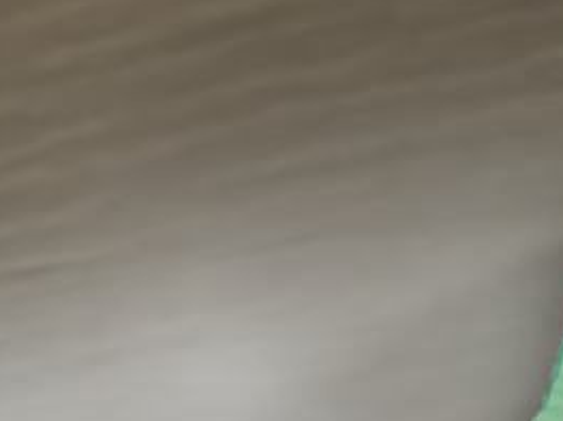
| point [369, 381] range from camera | 12 cm |
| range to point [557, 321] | 12 cm |
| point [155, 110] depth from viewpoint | 12 cm |
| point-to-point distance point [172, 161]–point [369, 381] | 3 cm |
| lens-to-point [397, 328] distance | 12 cm |
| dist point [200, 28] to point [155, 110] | 1 cm |
